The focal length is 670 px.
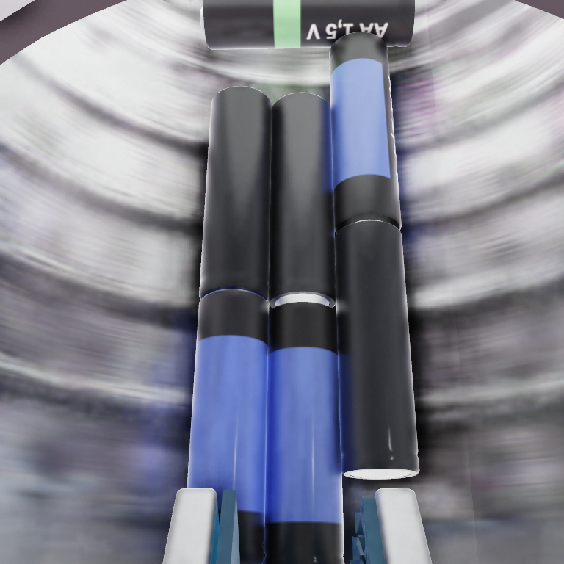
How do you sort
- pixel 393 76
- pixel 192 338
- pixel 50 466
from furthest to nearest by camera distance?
pixel 393 76, pixel 192 338, pixel 50 466

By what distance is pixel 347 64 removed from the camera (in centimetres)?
15.3

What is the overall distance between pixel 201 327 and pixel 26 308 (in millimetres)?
32

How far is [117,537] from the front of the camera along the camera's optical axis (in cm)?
11.9

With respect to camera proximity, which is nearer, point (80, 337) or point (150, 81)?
point (80, 337)

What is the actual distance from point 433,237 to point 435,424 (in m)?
0.04

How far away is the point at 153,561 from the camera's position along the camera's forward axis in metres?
0.12

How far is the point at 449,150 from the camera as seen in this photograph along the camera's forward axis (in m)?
0.15

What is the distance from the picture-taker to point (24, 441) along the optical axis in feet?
0.37

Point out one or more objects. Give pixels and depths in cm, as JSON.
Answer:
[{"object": "battery", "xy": [291, 387], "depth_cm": 12.4}]

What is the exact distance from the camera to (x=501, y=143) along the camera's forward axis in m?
0.14

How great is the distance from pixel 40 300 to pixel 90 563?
0.155 feet

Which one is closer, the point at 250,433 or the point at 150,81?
the point at 250,433

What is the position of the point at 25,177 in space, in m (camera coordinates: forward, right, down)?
(0.127, -0.049, -0.020)

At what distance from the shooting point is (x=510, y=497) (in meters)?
0.12

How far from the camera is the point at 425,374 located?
0.14m

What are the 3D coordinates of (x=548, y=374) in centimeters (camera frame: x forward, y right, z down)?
(12.1, 4.8, 1.7)

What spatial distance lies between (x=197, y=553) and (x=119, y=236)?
0.232 feet
